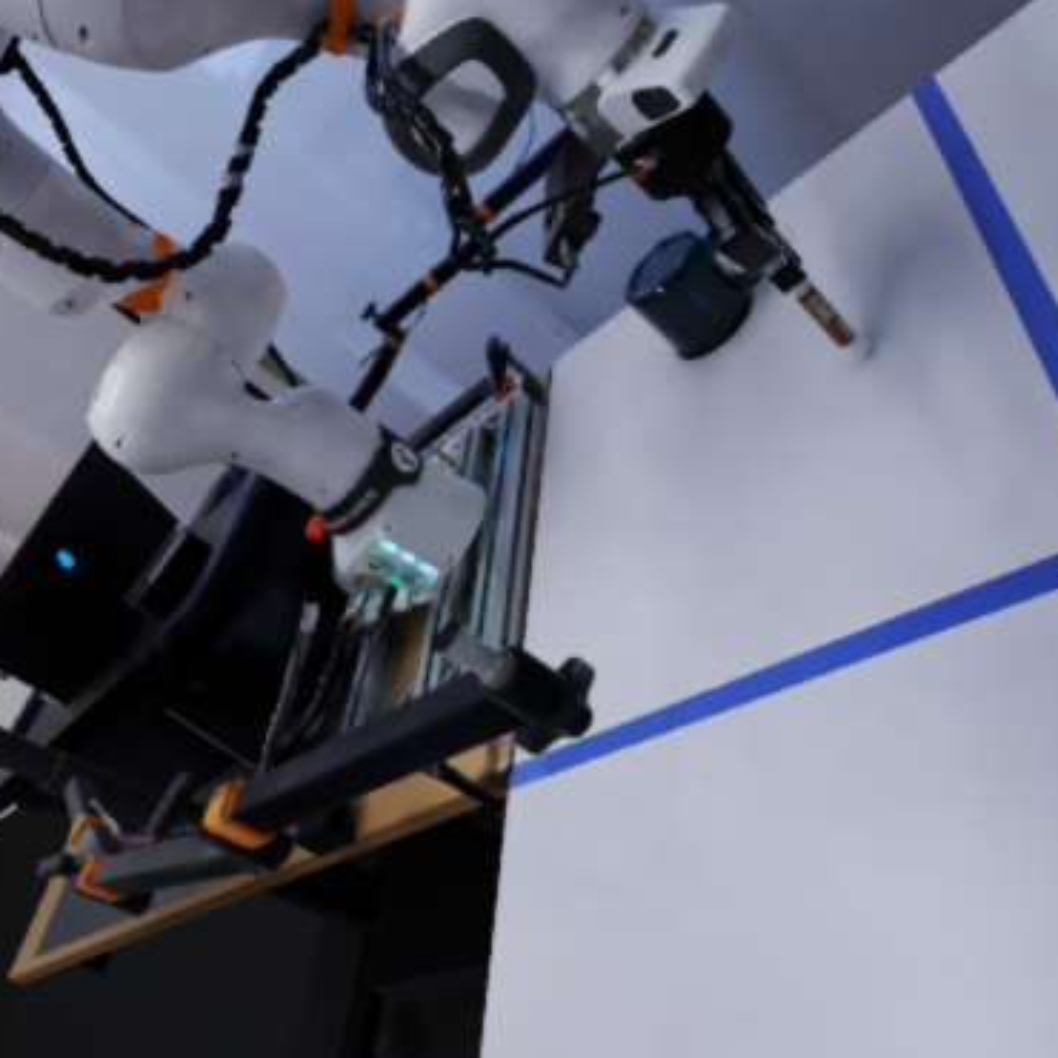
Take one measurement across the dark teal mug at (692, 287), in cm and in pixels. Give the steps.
Real span: about 12.8 cm
Edges: (652, 247), (736, 331)
Span in pixels = sqrt((736 - 652)^2 + (331 - 247)^2) = 119 px
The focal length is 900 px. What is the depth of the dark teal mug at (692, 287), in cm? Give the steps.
Depth = focal length * real span / span in pixels = 900 * 12.8 / 119 = 96.8 cm
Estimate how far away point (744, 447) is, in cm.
80.6
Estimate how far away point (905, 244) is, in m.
0.791
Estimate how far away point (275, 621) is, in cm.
107.4
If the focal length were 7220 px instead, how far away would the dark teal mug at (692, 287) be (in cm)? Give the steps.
Depth = focal length * real span / span in pixels = 7220 * 12.8 / 119 = 776.6 cm
